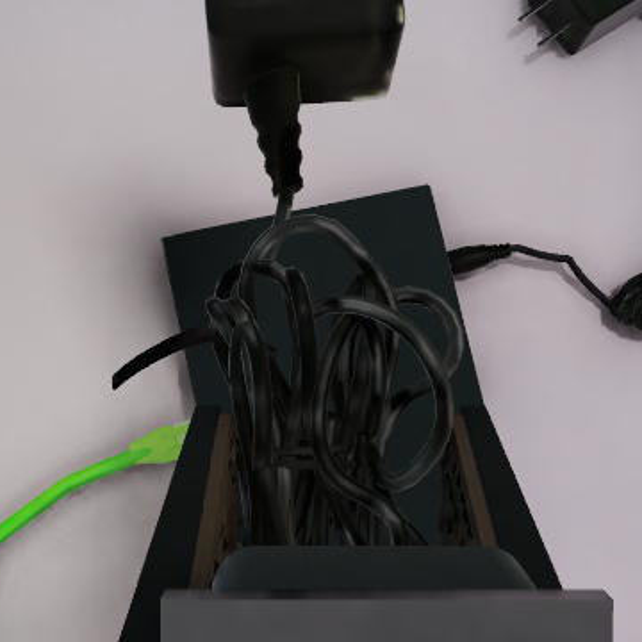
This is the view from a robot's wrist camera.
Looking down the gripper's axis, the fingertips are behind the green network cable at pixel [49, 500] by 0.133 m.
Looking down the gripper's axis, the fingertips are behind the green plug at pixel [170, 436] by 0.146 m.
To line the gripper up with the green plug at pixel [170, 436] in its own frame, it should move 0.054 m left and 0.088 m down.
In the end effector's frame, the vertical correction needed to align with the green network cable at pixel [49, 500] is 0.106 m down.
